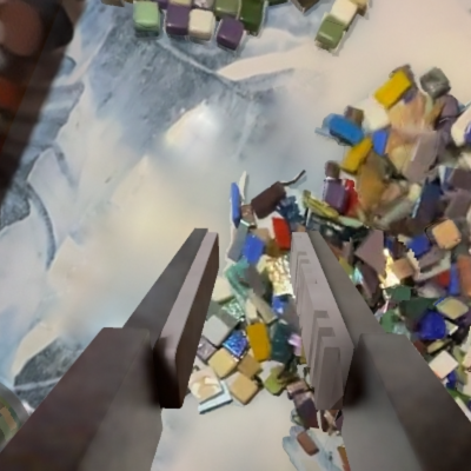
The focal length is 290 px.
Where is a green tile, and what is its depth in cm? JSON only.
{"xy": [146, 28], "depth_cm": 15.7}
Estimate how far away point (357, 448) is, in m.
0.037
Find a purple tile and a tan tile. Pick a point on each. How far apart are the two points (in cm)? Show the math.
Purple tile: pixel (332, 190), depth: about 15.3 cm
Tan tile: pixel (442, 238), depth: about 14.4 cm
Offset across the image: about 5.8 cm
Depth offset = 15.3 - 14.4 = 0.9 cm
Total distance = sqrt(offset across the image^2 + depth offset^2) = sqrt(5.8^2 + 0.9^2) = 5.9 cm
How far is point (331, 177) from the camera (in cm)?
15.9
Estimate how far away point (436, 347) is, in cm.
15.4
